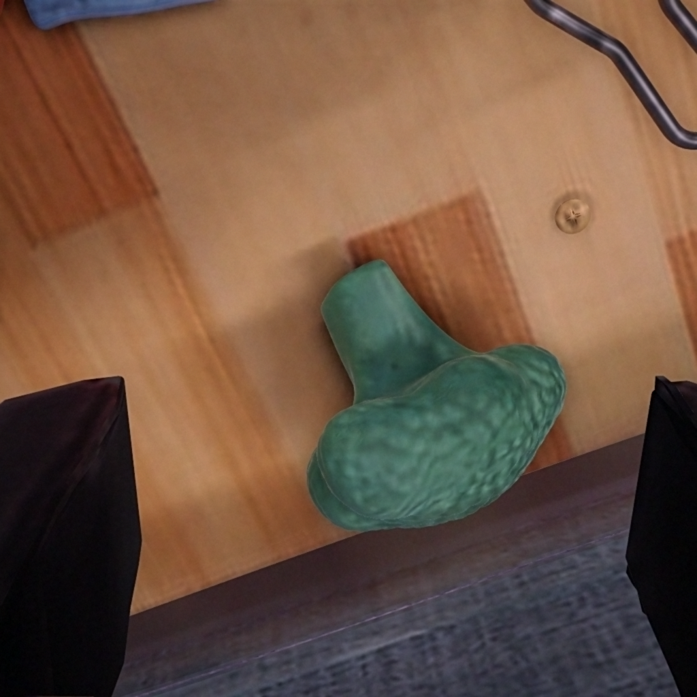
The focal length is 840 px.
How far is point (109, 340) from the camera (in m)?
0.180
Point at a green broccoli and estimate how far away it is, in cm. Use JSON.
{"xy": [452, 437], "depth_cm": 13.9}
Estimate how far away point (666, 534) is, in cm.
8.2
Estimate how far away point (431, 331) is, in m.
0.157
